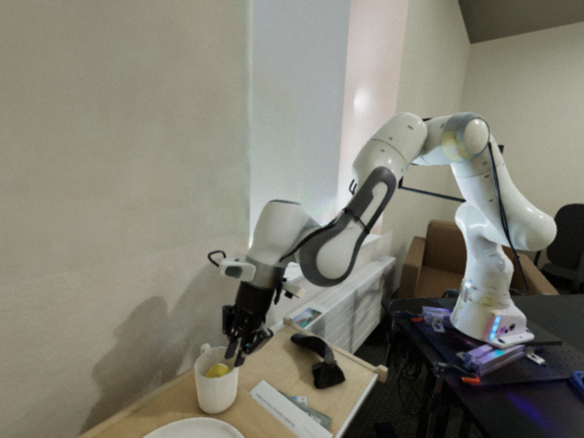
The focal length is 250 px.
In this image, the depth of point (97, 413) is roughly 629 mm.
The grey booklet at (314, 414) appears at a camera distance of 590 mm.
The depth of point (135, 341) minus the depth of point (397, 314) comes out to -200 mm.
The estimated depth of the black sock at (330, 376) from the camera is 668 mm.
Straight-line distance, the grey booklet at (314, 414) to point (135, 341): 474 mm.
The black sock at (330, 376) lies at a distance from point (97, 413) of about 562 mm.
